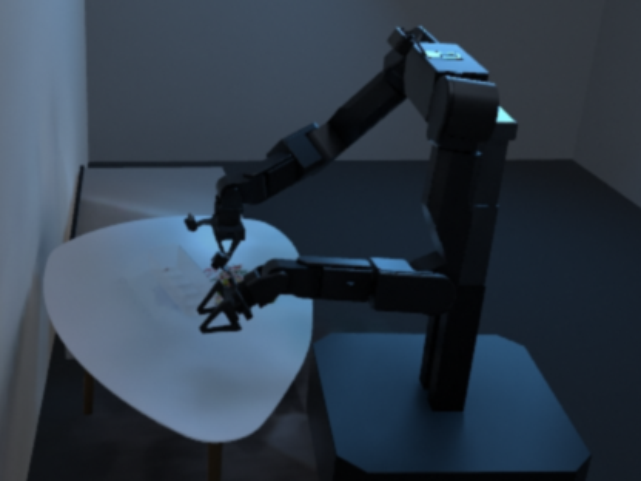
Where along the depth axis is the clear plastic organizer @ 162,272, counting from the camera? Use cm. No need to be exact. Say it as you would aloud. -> Two hundred twenty-one centimetres
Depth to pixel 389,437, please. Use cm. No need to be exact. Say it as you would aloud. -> Two hundred thirteen centimetres
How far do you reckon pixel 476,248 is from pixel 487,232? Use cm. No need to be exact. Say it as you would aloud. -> Five centimetres
